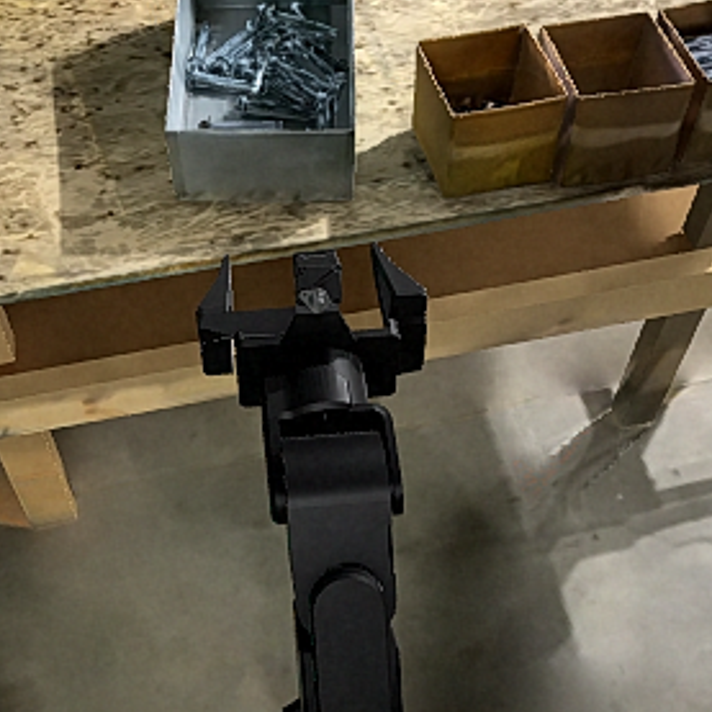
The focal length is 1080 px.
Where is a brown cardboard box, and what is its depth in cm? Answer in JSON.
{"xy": [610, 78], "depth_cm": 110.5}
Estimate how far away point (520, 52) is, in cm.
106.8
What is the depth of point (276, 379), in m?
0.649
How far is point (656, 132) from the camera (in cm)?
101.1
